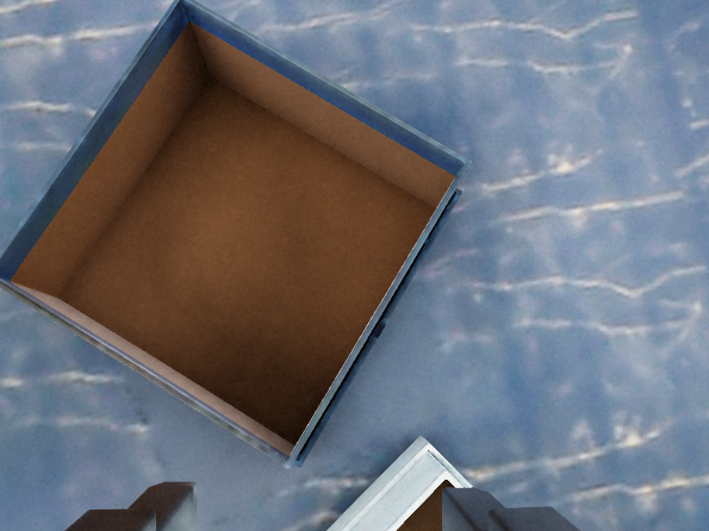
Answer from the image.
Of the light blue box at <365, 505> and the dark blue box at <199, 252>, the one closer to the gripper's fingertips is the light blue box.
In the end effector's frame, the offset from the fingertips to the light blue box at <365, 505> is 2 centimetres right, 3 centimetres down and 17 centimetres forward.
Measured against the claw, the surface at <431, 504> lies right.
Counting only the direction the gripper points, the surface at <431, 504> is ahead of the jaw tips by 19 centimetres.
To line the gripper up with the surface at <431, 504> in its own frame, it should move 5 centimetres right and 4 centimetres down.
